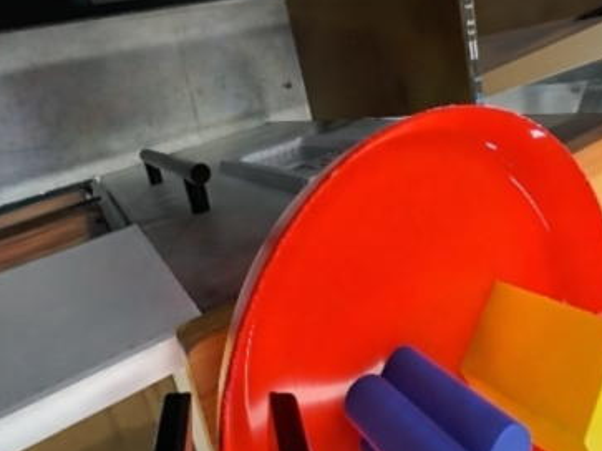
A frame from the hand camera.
How far off is the yellow block at pixel (574, 410) from whoever took this picture (centimeters)? No need to be exact.
Answer:
Around 16 centimetres.
The blue block at pixel (441, 425) and the spot at pixel (519, 297): how much farther off is the second one (centimeters)? No need to be exact.
Answer:
Around 4 centimetres.
Compared with the spot at pixel (279, 314), is the spot at pixel (387, 377) farther from the camera? (Y/N)
Answer:
Y.
